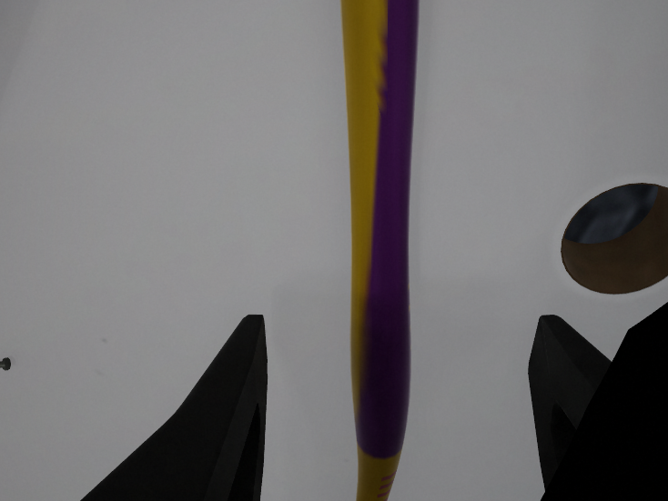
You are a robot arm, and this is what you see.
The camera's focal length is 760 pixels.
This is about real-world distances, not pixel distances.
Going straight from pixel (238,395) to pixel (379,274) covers 3.4 cm.
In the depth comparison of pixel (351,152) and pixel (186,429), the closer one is pixel (186,429).
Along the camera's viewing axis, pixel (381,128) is 10.9 cm out.
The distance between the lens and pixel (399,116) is 10.8 cm.
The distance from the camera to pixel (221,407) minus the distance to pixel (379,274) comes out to -2.6 cm.
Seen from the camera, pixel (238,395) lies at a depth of 10.0 cm.
